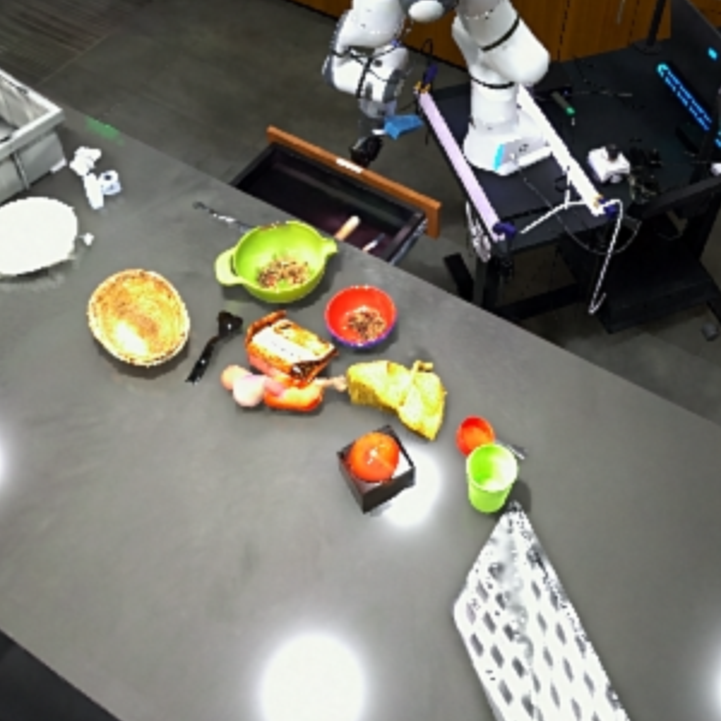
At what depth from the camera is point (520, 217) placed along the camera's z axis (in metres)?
2.160

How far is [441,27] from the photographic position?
3.496 meters

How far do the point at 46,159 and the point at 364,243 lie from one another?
756 millimetres

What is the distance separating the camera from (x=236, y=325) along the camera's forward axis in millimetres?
1910

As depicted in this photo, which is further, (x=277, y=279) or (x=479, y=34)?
(x=277, y=279)

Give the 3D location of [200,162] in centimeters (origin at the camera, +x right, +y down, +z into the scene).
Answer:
(-60.6, -75.1, 346.0)

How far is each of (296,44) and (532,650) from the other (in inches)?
117.37

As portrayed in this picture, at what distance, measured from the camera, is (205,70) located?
147.69 inches

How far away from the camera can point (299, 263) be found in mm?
1990

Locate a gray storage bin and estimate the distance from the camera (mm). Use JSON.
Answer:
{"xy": [25, 152], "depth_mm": 2077}

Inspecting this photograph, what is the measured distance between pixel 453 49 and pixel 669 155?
60.34 inches

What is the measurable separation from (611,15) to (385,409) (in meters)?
1.952

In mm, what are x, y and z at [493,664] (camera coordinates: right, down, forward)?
(213, 470, 1525)

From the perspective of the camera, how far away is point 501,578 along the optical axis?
1596 millimetres

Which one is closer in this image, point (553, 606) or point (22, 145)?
point (553, 606)

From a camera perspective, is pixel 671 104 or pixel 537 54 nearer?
pixel 537 54

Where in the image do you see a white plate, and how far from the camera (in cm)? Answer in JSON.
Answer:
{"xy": [30, 229], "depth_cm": 208.1}

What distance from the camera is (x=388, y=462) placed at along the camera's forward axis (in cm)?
162.6

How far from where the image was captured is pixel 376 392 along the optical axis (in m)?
1.745
